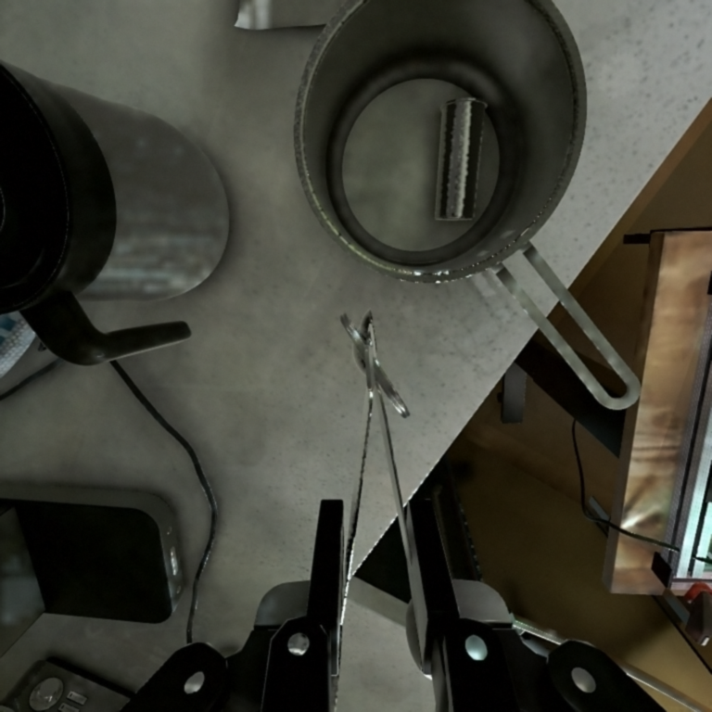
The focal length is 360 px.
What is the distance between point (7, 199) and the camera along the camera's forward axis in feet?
0.595

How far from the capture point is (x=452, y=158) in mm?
278

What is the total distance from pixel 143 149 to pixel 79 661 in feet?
2.384

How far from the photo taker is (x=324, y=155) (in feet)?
0.970

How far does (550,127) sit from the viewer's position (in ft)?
0.785

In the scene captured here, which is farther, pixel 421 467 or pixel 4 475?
pixel 4 475

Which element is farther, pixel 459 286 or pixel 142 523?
pixel 142 523

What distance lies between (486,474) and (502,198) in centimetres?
93.1

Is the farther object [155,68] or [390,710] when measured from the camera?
[390,710]

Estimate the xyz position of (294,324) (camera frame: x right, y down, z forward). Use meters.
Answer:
(-0.062, -0.032, 0.366)

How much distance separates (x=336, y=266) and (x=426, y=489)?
64.8cm

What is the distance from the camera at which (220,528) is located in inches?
17.73

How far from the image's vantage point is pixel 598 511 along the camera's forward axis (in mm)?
821

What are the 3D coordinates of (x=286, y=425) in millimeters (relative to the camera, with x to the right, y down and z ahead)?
(-78, 78, 401)

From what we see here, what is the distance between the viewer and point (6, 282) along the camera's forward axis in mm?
195

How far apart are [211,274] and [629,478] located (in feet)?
2.204

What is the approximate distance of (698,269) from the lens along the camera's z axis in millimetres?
477
